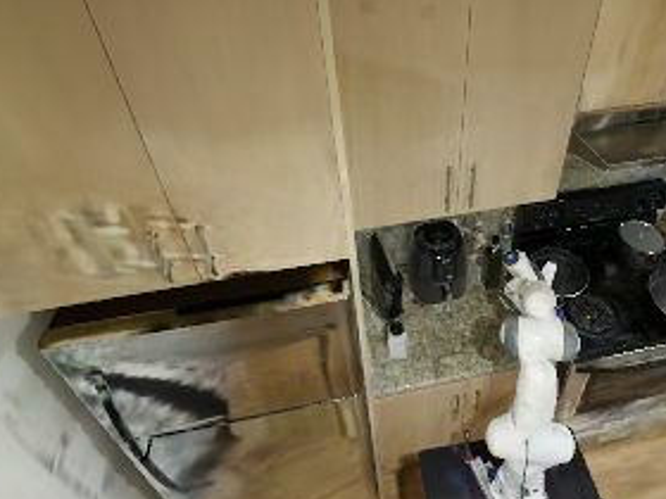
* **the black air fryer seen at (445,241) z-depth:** 1.98 meters.
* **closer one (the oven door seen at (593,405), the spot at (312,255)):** The spot at (312,255).
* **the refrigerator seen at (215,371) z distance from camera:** 1.43 meters.
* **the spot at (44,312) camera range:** 1.62 meters.
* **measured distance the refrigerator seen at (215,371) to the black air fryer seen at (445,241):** 1.04 meters.
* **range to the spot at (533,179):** 1.62 meters.
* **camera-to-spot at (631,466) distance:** 2.47 meters.
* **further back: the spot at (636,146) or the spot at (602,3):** The spot at (636,146).
